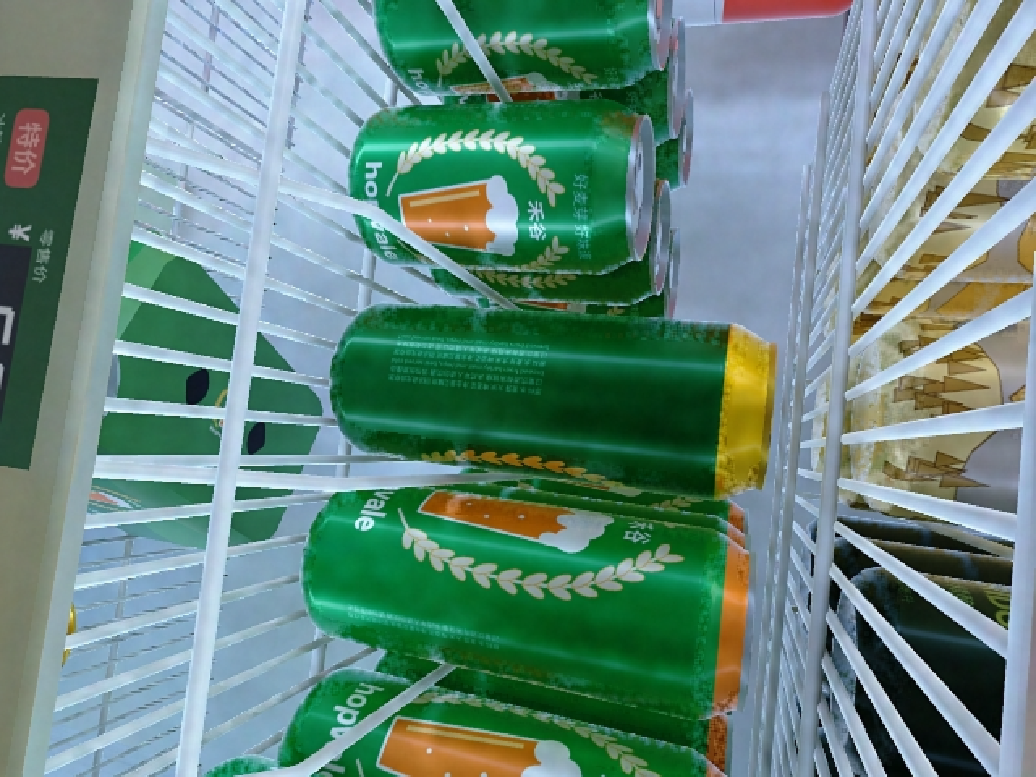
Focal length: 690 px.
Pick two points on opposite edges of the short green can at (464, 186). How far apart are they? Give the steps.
True span: about 12.5 cm
Opposite edges: (346, 186), (653, 186)
Span in pixels = 653 - 346 = 307 px
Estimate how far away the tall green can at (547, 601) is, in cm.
24.4
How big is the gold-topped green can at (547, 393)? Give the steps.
True span: about 16.1 cm
Opposite edges: (330, 372), (772, 416)
Span in pixels = sqrt((772 - 330)^2 + (416 - 372)^2) = 444 px
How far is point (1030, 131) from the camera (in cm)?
15.2
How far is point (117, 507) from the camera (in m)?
0.44
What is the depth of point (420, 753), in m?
0.25
